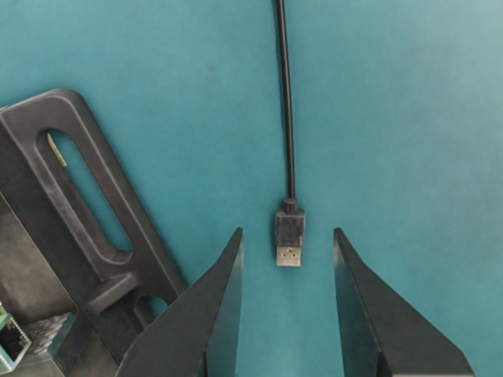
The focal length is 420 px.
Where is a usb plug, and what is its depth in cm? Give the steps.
Location: (286, 252)
Opposite edges: (275, 230), (304, 231)
Size in pixels = √((304 − 275)² + (231 − 230)²) = 29 px
Real size ≈ 1.4 cm
Depth = focal length × real size / size in pixels = 420 × 1.4 / 29 = 20.3 cm
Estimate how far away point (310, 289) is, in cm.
22.1
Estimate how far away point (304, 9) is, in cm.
16.6
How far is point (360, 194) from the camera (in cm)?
19.8
